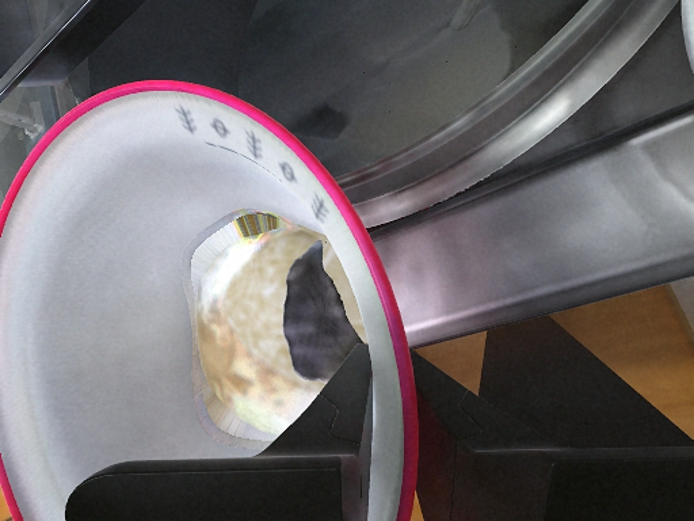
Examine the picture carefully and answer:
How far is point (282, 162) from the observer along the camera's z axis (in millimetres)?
92

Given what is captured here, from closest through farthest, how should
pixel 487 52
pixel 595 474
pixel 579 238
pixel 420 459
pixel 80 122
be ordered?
1. pixel 595 474
2. pixel 420 459
3. pixel 80 122
4. pixel 579 238
5. pixel 487 52

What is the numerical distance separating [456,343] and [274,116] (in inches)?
31.34

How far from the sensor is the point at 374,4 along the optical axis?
1.541 feet

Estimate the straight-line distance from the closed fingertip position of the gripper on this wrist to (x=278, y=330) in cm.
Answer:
7.1

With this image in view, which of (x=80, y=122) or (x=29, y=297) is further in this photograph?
(x=29, y=297)

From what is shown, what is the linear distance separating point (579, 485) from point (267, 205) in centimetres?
15.1

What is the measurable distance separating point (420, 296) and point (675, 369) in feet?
3.145

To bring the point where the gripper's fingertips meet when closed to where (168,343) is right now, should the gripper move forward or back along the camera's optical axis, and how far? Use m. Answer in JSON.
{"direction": "forward", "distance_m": 0.087}

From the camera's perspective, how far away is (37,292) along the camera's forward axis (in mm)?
152

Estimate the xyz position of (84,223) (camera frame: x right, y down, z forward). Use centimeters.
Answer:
(-11.5, -1.6, 15.0)

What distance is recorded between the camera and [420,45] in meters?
0.443

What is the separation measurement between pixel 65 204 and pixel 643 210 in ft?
0.911

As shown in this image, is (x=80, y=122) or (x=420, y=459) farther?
(x=80, y=122)

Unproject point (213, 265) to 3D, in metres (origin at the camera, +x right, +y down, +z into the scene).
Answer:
(-0.074, 0.003, 0.189)

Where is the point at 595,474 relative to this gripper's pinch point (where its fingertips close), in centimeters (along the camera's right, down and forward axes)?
(1.6, -1.0, -7.5)

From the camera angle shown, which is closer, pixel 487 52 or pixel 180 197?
pixel 180 197

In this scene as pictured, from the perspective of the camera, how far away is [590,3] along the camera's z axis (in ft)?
0.502

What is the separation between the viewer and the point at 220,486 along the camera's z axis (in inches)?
1.35

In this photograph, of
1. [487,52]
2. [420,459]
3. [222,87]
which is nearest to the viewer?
[420,459]

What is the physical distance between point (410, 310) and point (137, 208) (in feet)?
0.551

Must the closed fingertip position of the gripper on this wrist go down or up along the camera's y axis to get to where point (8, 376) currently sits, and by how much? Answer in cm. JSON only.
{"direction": "down", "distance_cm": 1.9}

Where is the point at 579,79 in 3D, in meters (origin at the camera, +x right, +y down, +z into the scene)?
(0.130, -0.101, 0.192)

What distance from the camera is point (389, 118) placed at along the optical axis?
0.457m

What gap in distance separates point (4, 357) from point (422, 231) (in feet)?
0.736

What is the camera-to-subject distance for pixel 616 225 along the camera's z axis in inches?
7.41

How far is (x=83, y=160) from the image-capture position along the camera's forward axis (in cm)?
13.0
